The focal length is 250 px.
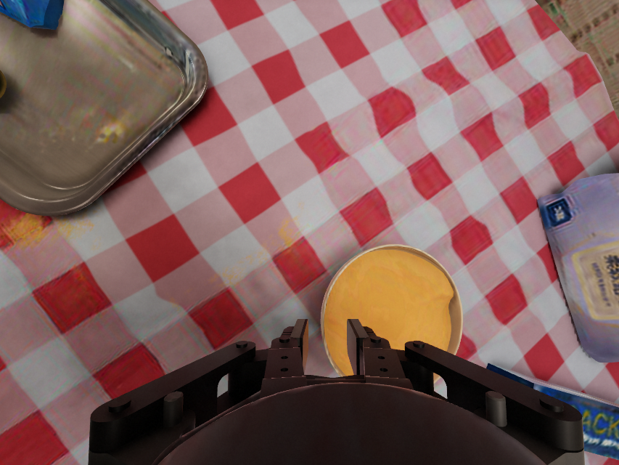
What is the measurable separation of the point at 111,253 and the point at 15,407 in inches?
5.26

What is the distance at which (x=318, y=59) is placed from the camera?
0.263 m

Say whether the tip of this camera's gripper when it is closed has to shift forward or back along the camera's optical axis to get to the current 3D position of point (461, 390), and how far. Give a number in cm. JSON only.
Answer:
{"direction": "back", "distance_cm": 7.0}

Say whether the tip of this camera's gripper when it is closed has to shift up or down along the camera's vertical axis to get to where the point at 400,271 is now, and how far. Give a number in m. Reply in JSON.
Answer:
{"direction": "up", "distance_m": 0.032}

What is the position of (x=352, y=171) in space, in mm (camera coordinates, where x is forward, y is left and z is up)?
(261, -45, 64)

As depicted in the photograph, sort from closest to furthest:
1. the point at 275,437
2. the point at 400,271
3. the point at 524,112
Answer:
the point at 275,437, the point at 400,271, the point at 524,112

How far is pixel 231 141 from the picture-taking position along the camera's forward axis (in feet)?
0.805

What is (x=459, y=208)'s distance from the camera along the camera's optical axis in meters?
0.276

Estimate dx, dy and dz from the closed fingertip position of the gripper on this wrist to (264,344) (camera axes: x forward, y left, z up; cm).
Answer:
(8.2, 5.3, -3.9)

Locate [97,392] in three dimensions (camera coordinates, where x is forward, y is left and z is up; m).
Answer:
(0.217, 0.173, -0.131)

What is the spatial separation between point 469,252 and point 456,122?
0.489 ft

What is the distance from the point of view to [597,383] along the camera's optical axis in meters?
0.288

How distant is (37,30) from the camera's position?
0.227 meters

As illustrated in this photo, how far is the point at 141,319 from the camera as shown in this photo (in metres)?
0.225

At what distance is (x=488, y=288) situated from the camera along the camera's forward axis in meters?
0.275

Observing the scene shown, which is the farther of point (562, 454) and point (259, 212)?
point (259, 212)

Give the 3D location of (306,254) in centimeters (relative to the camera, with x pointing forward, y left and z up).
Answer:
(24.9, 0.2, -2.2)

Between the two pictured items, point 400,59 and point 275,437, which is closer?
point 275,437

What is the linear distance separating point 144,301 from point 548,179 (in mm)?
456

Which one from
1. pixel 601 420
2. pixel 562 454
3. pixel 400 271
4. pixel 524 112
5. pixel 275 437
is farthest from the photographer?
pixel 524 112

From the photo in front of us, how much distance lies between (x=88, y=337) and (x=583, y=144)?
0.565m

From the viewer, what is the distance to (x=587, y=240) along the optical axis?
0.268 m

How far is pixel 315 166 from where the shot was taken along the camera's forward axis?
0.255m

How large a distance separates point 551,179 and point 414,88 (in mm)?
202

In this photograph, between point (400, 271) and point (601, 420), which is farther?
point (601, 420)

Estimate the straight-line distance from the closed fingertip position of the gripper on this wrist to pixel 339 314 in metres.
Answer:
0.047

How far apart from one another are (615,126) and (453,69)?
0.231 m
